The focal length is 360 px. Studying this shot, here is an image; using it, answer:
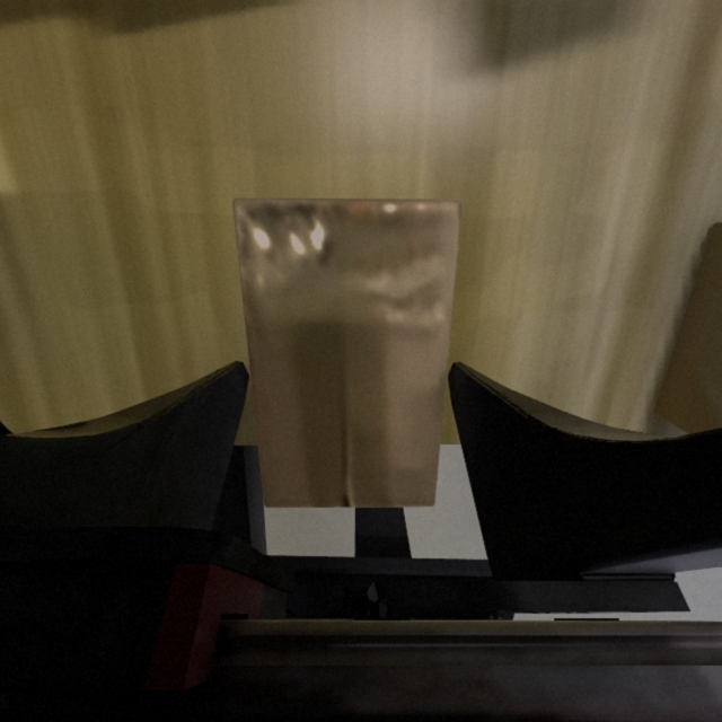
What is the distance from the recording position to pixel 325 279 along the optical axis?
0.456ft

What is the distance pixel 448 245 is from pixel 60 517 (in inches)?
5.22

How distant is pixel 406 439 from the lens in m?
0.163

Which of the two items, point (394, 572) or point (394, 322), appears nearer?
point (394, 322)

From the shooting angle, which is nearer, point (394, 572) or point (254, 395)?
point (254, 395)

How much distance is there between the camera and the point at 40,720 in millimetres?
28

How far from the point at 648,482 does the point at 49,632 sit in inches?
2.82

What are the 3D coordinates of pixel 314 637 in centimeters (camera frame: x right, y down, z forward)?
(-0.4, 2.4, 3.1)

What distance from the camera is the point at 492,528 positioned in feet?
0.367

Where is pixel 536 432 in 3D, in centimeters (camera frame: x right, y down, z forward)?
(4.1, 1.7, 8.4)

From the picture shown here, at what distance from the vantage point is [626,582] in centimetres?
7.1

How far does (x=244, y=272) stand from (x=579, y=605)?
137 millimetres

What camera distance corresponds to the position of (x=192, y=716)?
2.8cm

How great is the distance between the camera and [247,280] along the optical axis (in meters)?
0.139

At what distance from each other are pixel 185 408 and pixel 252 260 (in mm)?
63

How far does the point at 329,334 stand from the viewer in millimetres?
146

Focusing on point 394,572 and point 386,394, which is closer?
point 386,394
